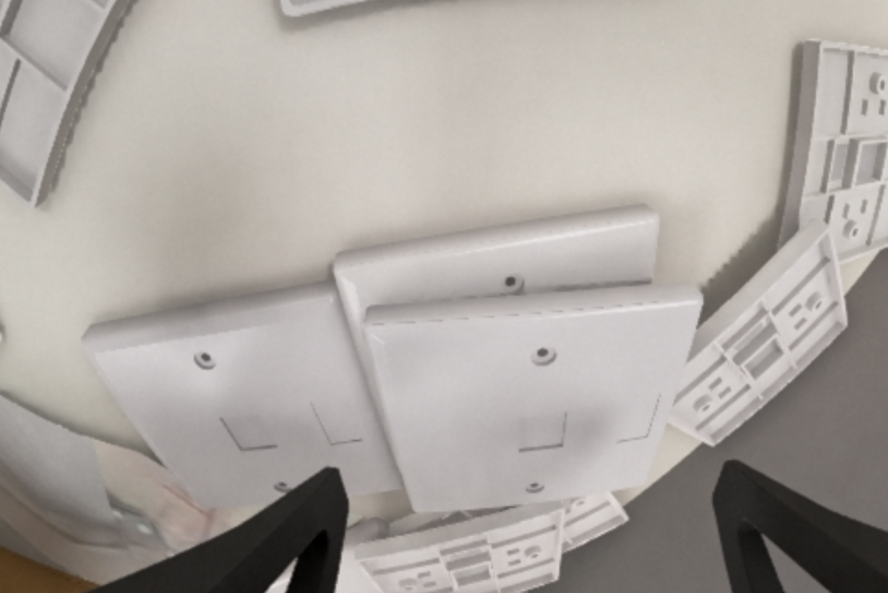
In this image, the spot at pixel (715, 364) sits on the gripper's right.
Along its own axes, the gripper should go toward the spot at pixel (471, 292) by 1.6 cm left and 3.5 cm up.
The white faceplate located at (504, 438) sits 3.5 cm from the gripper's fingertips.
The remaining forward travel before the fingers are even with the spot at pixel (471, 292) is 3.6 cm.
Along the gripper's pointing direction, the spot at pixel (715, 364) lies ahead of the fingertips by 6.1 cm.
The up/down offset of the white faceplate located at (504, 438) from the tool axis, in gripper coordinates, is 1.1 cm down.
